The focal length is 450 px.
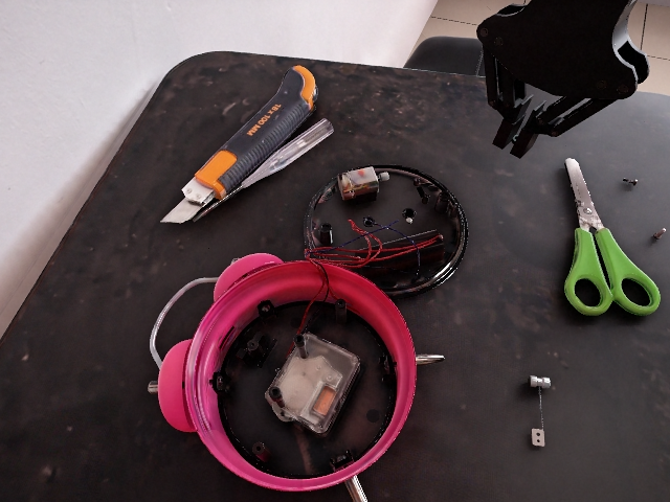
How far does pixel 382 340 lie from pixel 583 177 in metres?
0.212

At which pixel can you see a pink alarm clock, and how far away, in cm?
[332, 404], 23.8 cm

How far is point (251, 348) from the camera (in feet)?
0.836

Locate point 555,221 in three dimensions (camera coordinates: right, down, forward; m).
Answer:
(0.159, -0.022, 0.335)

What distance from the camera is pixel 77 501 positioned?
248 millimetres

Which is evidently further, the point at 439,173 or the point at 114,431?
the point at 439,173

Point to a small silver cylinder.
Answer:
(545, 381)

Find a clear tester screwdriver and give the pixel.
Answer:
(314, 136)

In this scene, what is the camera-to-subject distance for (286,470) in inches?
9.29

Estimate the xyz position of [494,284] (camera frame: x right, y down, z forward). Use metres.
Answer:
(0.107, 0.023, 0.310)

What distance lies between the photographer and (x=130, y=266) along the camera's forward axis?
1.071 feet

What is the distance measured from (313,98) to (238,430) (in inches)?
10.80

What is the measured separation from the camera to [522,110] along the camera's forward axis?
0.948 feet

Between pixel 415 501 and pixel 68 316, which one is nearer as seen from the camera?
pixel 415 501

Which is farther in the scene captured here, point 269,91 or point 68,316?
point 269,91

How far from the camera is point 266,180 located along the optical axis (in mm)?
364

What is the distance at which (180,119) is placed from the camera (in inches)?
15.95

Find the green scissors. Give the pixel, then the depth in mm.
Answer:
[621, 261], 308 mm

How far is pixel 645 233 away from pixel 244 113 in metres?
0.329

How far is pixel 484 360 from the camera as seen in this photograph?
28.4 centimetres

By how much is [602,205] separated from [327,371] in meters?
0.243
